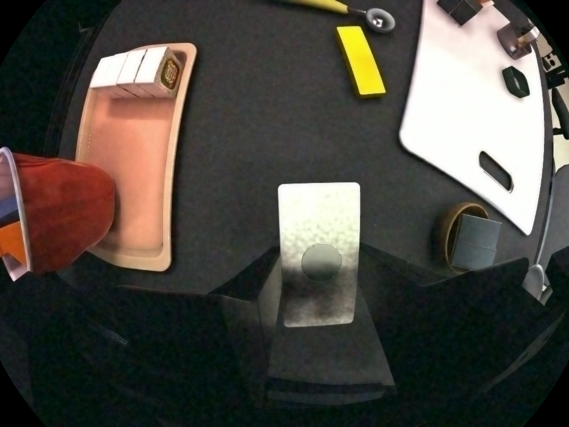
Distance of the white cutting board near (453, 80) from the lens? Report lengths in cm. 15.2 centimeters
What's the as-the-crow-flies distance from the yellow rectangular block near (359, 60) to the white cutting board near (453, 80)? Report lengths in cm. 11.1 centimeters
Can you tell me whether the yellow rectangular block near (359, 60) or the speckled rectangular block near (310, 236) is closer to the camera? the speckled rectangular block
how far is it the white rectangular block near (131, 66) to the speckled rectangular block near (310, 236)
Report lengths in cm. 19.3 centimeters
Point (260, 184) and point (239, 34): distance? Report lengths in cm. 15.0 centimeters
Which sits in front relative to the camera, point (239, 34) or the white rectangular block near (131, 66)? the white rectangular block near (131, 66)
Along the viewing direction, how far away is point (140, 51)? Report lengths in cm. 12.2 centimeters
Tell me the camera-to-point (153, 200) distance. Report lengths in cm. 17.7 centimeters
